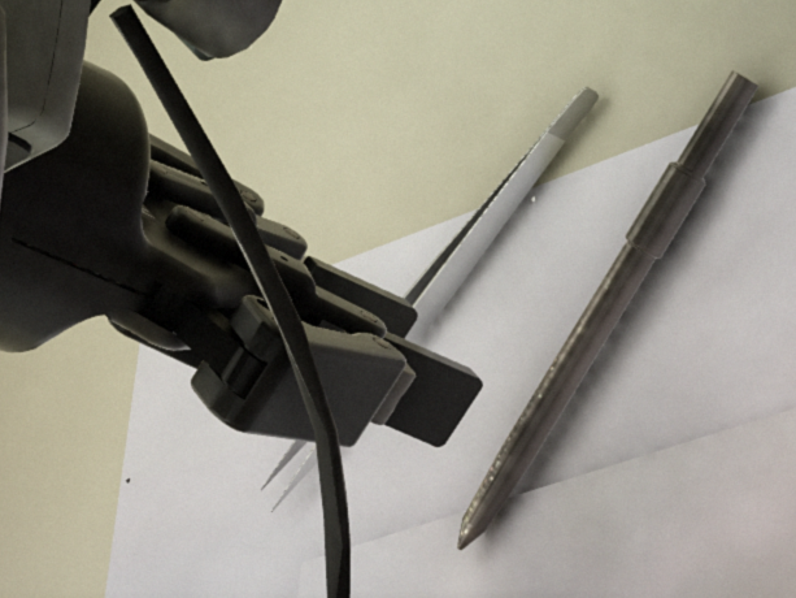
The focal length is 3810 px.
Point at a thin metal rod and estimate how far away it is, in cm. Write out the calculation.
Location: (490, 497)
Edge pixels: (458, 548), (746, 76)
Apparent size = √((746 - 458)² + (548 - 76)²) = 553 px
Physical size ≈ 15.0 cm
Distance = focal length × physical size / apparent size = 3810 × 15.0 / 553 = 103.3 cm
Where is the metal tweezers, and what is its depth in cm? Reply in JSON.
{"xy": [527, 172], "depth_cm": 107.9}
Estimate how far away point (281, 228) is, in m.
1.020
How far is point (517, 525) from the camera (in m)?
1.032
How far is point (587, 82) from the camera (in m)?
1.082
